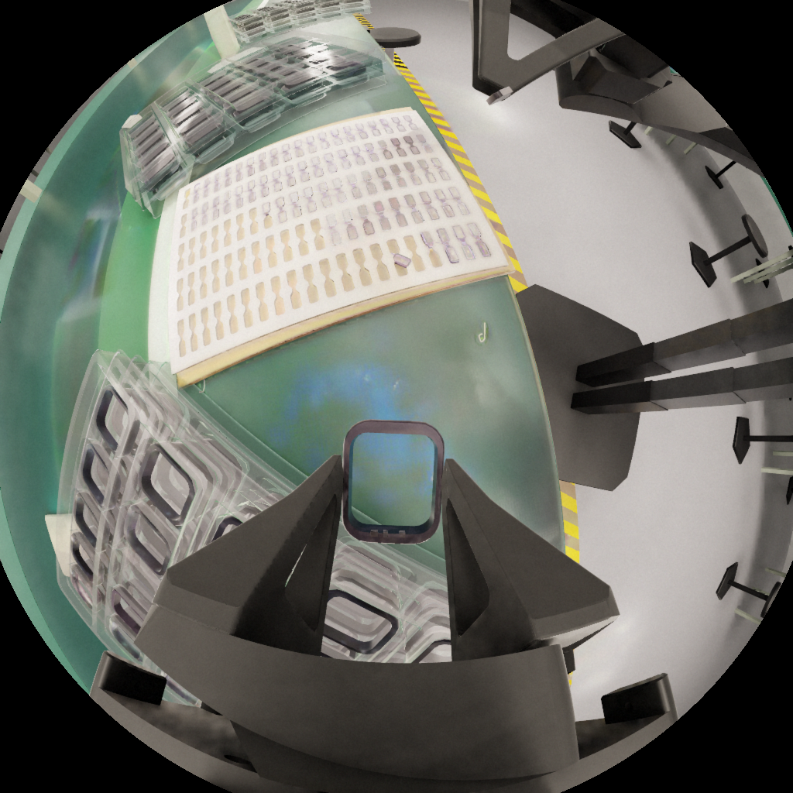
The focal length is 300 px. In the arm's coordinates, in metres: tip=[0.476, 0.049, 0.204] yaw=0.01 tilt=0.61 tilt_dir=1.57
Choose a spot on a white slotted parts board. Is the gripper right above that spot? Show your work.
White slotted parts board: pixel (271, 288)
Spot straight below the gripper: (393, 444)
Error right in the image ~ -0.106 m
Error up in the image ~ 0.122 m
Image right, in the arm's axes = (cos(yaw), sin(yaw)) = (cos(0.01), sin(0.01)) = (1.000, 0.010)
Image up, in the arm's axes = (-sin(yaw), cos(yaw)) = (-0.010, 1.000)
Move = error right * image right + error up * image up = -0.106 * (1.000, 0.010) + 0.122 * (-0.010, 1.000) = (-0.107, 0.121) m
New position = tip + move = (0.476, 0.049) + (-0.107, 0.121) = (0.369, 0.170) m
Distance to move = sqrt((-0.107)**2 + 0.121**2) = 0.162 m
Lined up (within 0.02 m)? 0.162 >= 0.02, so no
